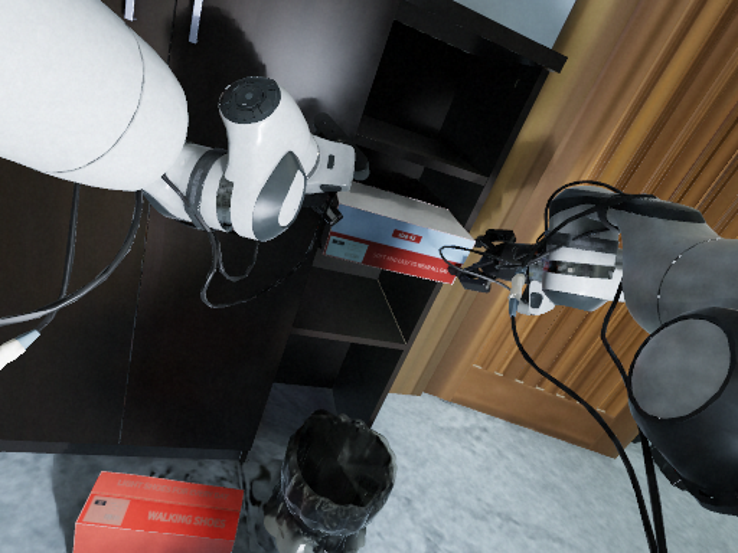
what depth is the lined trash bin seen at 335,510 at
[cm] Leave out the unit.
Answer: 87.7
what depth is the point at 290,316 at
[cm] Leave out the unit.
Answer: 93.2
what depth is the point at 731,425 at
[cm] Leave out the unit.
Answer: 22.2
what depth is the point at 278,100 at
[cm] Leave out the unit.
Answer: 45.8
what depth is the point at 372,74 at
[cm] Leave out the unit.
Answer: 71.2
what depth is the point at 304,310 at
[cm] Leave out the unit.
Answer: 105.0
Where along the depth axis is the point at 166,255, counting from the camera, in cm? Leave out the unit.
Answer: 80.0
